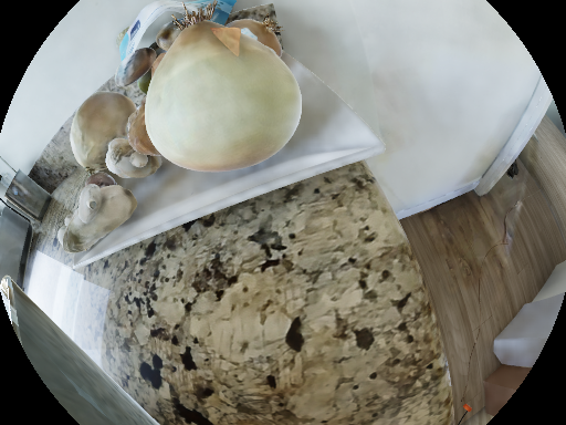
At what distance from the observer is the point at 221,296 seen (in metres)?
0.107

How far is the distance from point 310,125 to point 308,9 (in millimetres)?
261

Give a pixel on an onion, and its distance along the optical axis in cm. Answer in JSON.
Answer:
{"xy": [224, 95], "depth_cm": 6.9}

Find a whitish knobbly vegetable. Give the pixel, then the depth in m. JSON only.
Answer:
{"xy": [93, 221], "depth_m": 0.104}

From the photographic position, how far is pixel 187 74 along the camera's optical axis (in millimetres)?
64

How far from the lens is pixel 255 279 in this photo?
109 mm

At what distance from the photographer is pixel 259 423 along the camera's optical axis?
0.217ft

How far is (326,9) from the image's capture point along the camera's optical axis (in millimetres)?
202

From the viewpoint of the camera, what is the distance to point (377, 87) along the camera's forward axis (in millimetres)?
350

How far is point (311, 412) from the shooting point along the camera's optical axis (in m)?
0.067

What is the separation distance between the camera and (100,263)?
0.450ft

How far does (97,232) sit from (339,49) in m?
0.426

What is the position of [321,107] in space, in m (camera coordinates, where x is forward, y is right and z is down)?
(0.138, 0.029, -0.079)

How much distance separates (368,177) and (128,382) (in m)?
0.236

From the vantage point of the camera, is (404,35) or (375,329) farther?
(404,35)

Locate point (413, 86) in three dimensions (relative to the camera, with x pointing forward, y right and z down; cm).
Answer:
(34.8, 31.5, -30.1)

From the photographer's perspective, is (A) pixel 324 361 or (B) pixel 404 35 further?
(B) pixel 404 35

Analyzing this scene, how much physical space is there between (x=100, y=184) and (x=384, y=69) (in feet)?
1.637

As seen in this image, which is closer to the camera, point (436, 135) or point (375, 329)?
point (375, 329)
